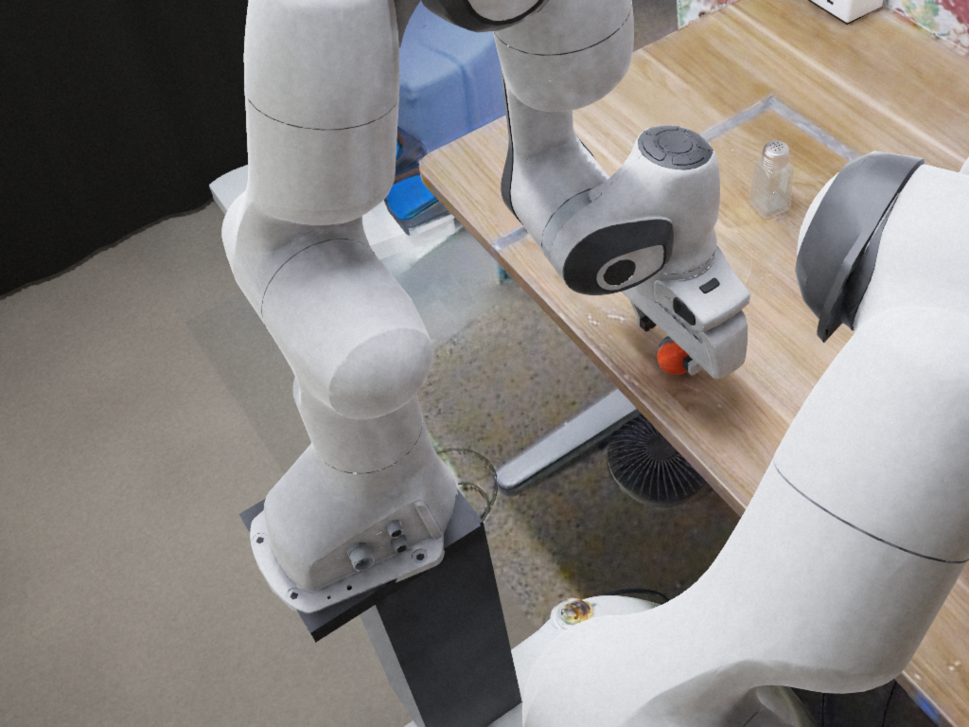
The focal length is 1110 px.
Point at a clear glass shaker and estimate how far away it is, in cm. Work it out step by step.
Position in the image: (764, 199)
Opposite edges: (751, 186), (791, 192)
Size in pixels = sqrt((791 - 751)^2 + (192 - 186)^2) = 40 px
Physical size ≈ 5.0 cm
Distance from the camera = focal length * physical size / size in pixels = 1110 * 5.0 / 40 = 138.8 cm
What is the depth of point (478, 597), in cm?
128.4
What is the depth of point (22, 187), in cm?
252.6
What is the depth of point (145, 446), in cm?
237.8
